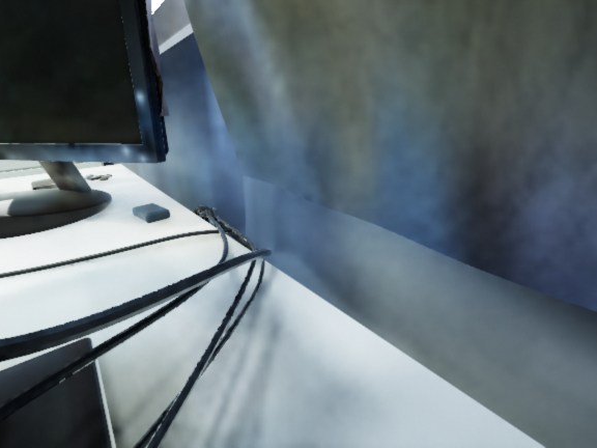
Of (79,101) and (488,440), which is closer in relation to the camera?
(488,440)

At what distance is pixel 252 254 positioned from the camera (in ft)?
0.716

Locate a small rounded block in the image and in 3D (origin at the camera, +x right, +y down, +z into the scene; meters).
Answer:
[154,214], at (-0.199, -0.013, 0.382)

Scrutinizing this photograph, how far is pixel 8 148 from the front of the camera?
0.340 metres

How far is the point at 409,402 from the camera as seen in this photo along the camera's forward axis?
0.150 meters

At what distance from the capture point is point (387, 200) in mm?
175

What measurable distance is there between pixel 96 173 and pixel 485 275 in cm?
87.1

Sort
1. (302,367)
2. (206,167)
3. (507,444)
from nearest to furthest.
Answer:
1. (507,444)
2. (302,367)
3. (206,167)

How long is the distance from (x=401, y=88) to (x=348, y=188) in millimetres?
72

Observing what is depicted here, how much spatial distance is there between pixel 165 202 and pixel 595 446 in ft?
1.656

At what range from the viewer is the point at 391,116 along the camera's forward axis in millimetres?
148

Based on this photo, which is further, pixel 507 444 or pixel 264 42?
pixel 264 42

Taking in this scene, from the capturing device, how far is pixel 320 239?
0.301 metres

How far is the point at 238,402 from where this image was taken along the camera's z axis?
0.475 feet

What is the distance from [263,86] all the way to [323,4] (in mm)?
82

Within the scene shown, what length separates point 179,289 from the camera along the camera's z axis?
14.1 cm

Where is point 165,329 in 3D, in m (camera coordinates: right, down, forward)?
(-0.092, 0.072, 0.191)

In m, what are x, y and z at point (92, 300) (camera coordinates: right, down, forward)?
(-0.167, 0.062, 0.219)
